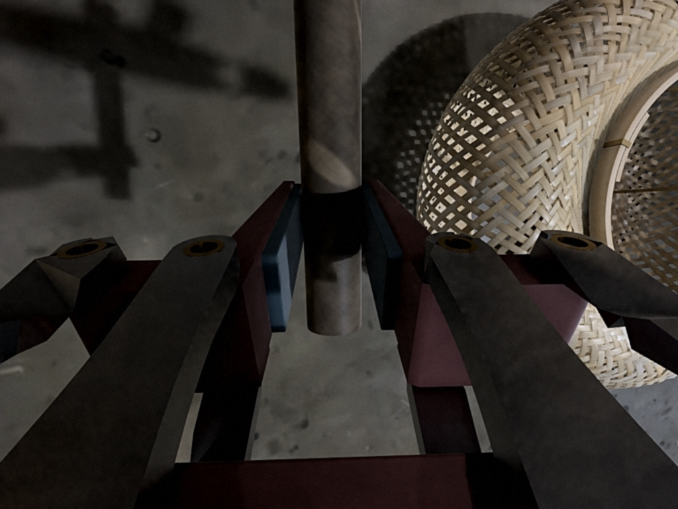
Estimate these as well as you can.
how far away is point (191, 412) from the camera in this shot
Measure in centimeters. Estimated at 39.3 centimeters.
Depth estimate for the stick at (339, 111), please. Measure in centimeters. I'd say 9.2 centimeters.
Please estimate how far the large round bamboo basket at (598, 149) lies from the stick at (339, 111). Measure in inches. roughly 10.3 inches
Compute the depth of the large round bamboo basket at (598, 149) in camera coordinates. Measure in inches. Around 9.3 inches.
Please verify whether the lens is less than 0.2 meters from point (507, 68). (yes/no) no
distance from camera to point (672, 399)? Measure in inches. 21.2 inches from the camera.
